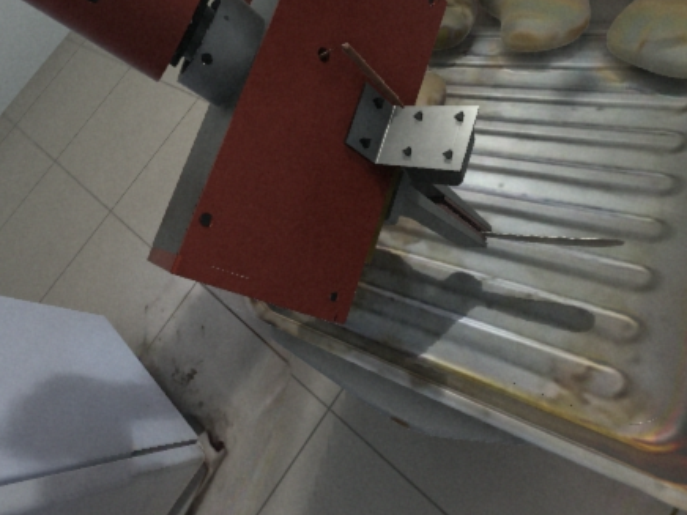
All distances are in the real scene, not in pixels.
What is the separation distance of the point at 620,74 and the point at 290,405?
38.12 inches

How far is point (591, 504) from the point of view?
0.748 meters

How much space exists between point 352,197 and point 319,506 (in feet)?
3.238

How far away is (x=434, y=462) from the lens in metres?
0.846

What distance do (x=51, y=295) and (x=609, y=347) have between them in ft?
6.142

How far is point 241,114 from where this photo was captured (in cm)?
11.0

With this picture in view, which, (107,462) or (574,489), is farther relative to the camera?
(574,489)

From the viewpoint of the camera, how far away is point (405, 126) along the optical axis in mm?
145

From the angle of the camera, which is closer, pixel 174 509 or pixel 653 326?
pixel 653 326

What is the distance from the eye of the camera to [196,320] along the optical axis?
1169 millimetres

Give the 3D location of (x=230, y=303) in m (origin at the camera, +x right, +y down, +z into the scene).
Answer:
(-0.109, 0.043, 0.327)

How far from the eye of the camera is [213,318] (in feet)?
3.777

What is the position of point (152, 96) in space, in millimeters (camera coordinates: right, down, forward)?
(-965, -808, 1677)

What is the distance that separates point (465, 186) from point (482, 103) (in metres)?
0.084

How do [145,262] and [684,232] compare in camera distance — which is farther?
[145,262]

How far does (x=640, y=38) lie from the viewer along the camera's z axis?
0.266 meters

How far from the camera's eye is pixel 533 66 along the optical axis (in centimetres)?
31.3
